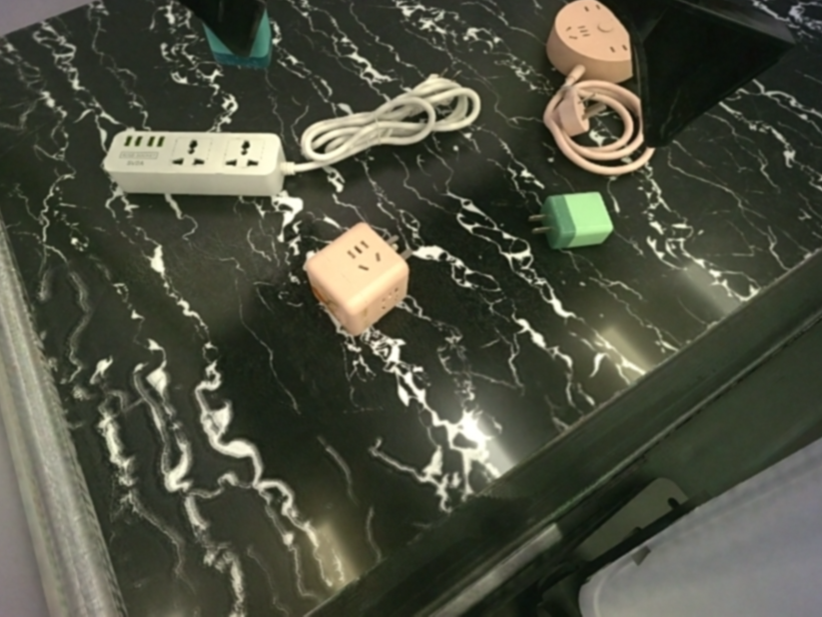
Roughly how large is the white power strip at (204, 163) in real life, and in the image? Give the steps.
Real size ≈ 17.2 cm
Edge pixels: (103, 162), (293, 165)
Size in pixels = √((293 − 103)² + (165 − 162)²) = 190 px
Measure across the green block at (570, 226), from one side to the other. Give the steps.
Real size ≈ 4.5 cm
Edge pixels: (566, 194), (573, 246)
Size in pixels = √((573 − 566)² + (246 − 194)²) = 52 px
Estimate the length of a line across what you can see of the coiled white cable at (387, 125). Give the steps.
Real size ≈ 16.6 cm
Edge pixels: (309, 158), (473, 90)
Size in pixels = √((473 − 309)² + (158 − 90)²) = 178 px
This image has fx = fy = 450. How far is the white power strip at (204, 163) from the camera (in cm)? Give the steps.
Distance = focal length × real size / size in pixels = 450 × 17.2 / 190 = 40.7 cm
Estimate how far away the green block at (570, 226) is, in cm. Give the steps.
Distance = focal length × real size / size in pixels = 450 × 4.5 / 52 = 38.9 cm
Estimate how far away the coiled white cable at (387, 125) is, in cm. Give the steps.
Distance = focal length × real size / size in pixels = 450 × 16.6 / 178 = 42.0 cm
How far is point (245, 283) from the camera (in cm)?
38.9
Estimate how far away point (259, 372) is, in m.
0.35
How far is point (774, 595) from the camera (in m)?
0.07
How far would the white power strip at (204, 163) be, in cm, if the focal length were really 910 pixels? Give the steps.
Distance = focal length × real size / size in pixels = 910 × 17.2 / 190 = 82.4 cm
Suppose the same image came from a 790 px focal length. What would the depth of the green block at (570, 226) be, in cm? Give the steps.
Distance = focal length × real size / size in pixels = 790 × 4.5 / 52 = 68.4 cm
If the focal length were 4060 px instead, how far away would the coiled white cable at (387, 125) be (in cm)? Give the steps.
Distance = focal length × real size / size in pixels = 4060 × 16.6 / 178 = 378.6 cm
